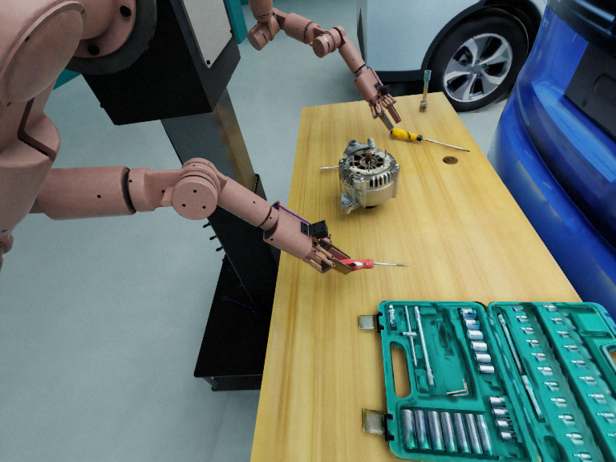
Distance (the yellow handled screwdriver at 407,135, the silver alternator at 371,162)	35.8 centimetres
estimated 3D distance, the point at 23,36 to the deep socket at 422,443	57.6 centimetres
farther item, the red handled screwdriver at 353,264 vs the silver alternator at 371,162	the silver alternator
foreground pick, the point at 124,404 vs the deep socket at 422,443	the deep socket at 422,443
